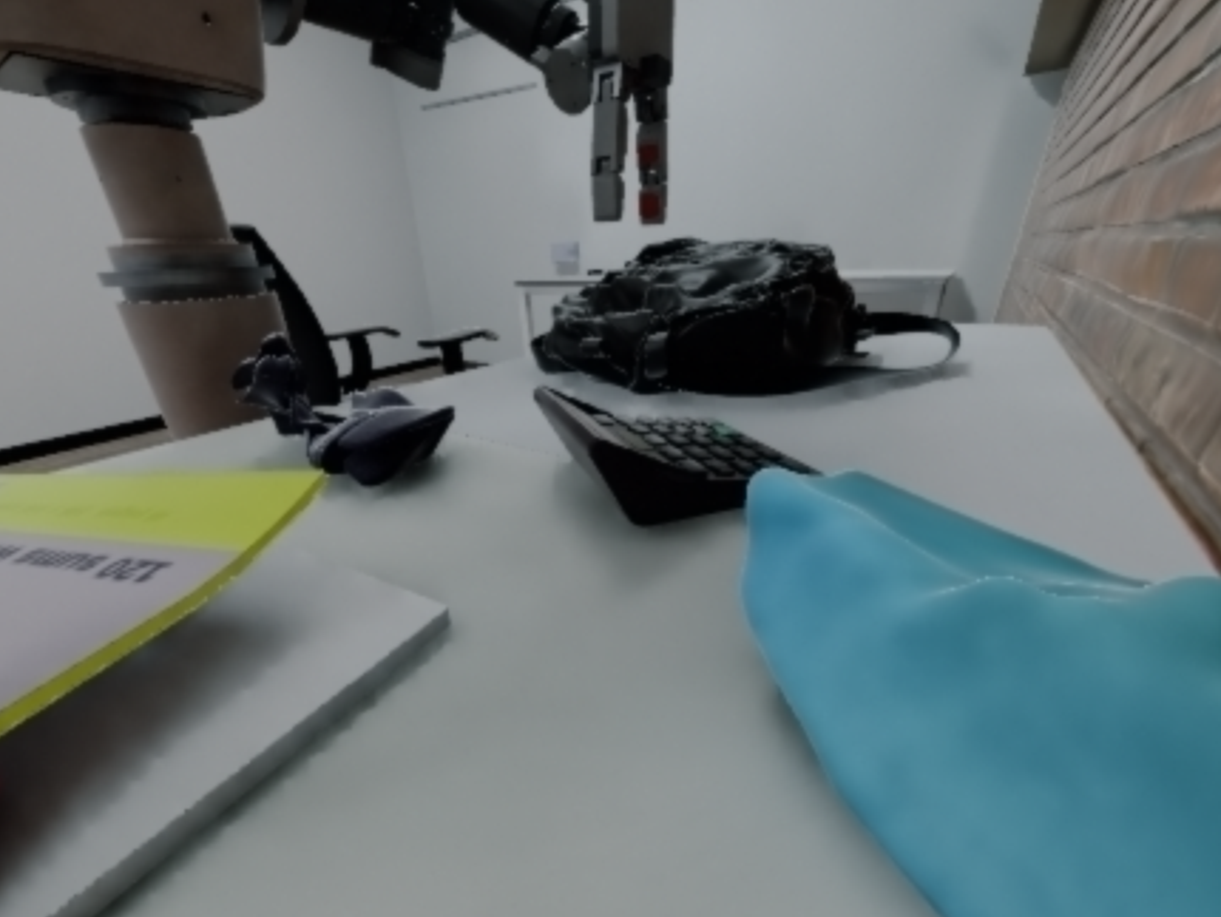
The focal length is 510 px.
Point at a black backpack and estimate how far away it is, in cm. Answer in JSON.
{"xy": [640, 339], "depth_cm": 47.0}
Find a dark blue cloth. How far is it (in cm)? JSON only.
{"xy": [384, 452], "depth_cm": 30.2}
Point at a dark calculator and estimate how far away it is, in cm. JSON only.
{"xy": [722, 455], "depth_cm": 27.8}
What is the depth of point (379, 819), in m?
0.123
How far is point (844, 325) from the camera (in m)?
0.588
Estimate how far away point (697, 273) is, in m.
0.570
